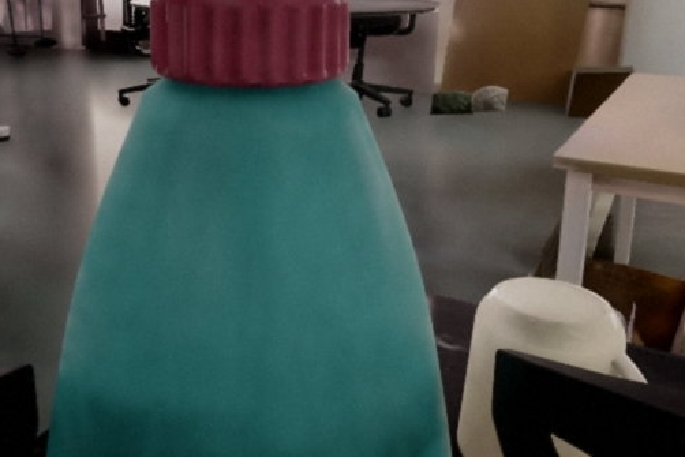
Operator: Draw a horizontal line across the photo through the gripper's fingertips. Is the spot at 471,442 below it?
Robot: Yes.
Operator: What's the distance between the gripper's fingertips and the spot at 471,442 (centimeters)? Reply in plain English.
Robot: About 30.5 centimeters from the spot at 471,442.
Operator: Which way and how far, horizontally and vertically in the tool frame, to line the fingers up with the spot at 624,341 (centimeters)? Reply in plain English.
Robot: In gripper coordinates, pointing the fingers straight at the spot at 624,341 calls for a shift of 18.3 centimeters right and 10.5 centimeters down.
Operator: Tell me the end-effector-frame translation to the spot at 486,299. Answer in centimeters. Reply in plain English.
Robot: Move the gripper 11.8 centimeters right, 9.5 centimeters down and 24.9 centimeters forward.
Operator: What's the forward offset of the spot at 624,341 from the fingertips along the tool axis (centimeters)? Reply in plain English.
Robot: Roughly 21.7 centimeters ahead of the tips.
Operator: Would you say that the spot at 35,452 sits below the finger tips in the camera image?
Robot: Yes.
